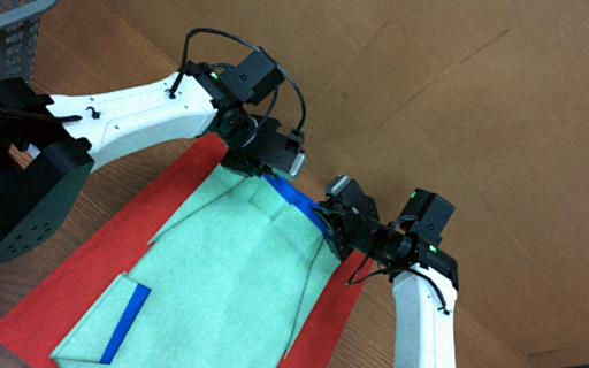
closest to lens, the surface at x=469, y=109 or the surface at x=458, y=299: The surface at x=469, y=109.
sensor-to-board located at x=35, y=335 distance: 20.6 inches.
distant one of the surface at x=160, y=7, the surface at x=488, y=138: The surface at x=160, y=7.
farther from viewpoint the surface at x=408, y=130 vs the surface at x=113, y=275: The surface at x=408, y=130.
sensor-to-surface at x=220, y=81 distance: 19.9 inches.
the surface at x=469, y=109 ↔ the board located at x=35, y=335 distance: 28.2 inches.
